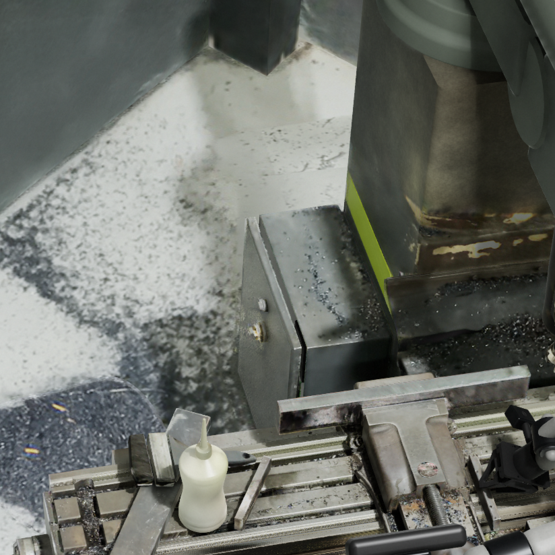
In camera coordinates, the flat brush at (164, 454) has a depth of 374cm.
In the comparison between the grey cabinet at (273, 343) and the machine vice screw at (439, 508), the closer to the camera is the machine vice screw.
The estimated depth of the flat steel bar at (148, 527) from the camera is 365cm.
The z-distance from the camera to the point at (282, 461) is 382cm.
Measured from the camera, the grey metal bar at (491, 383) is 380cm away.
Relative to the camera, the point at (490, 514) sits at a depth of 371cm.
